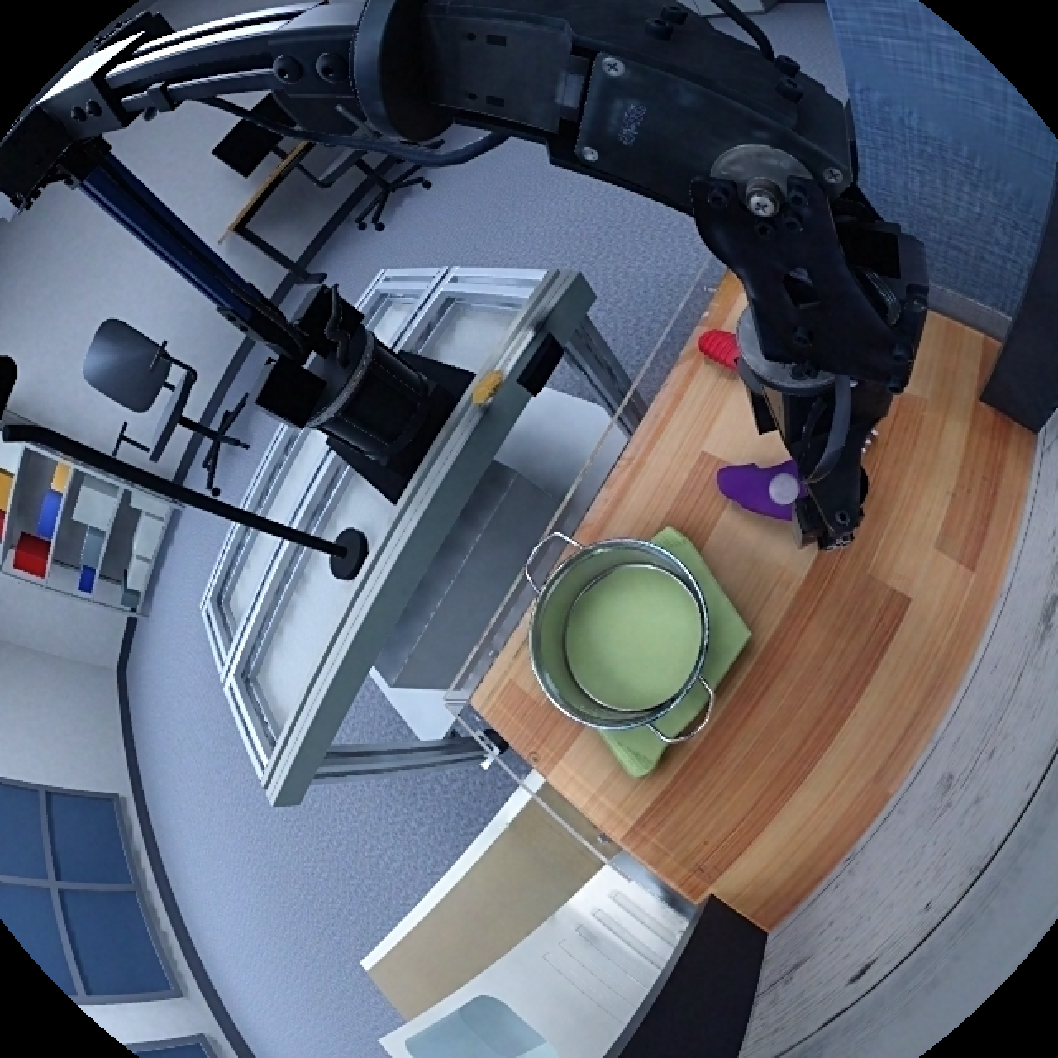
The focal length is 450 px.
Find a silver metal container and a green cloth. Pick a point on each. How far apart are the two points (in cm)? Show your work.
Silver metal container: pixel (595, 559), depth ≈ 23.9 cm
Green cloth: pixel (632, 652), depth ≈ 23.2 cm
Gap across the image ≈ 5.3 cm
Depth gap = 23.9 − 23.2 = 0.7 cm
Distance = √(gap across the image² + depth gap²) = √(5.3² + 0.7²) = 5.3 cm
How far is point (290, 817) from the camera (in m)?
1.100
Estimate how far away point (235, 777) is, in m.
1.335
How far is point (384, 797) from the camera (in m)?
0.930
